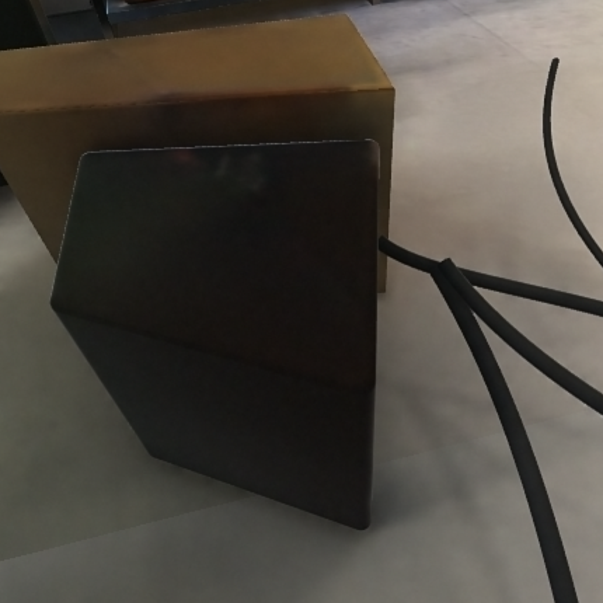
Checking: how far is the dark case @ x=246, y=330 from my camera right now in centimetres? A rough figure will do.
17 centimeters.
I need to know: is pixel x=7, y=456 nearer the camera than pixel x=146, y=197 is? (yes/no)
No.
Kindly provide the distance between pixel x=453, y=546 and the dark case @ x=246, y=330. [centimetres] A rough figure will do.
14 centimeters.
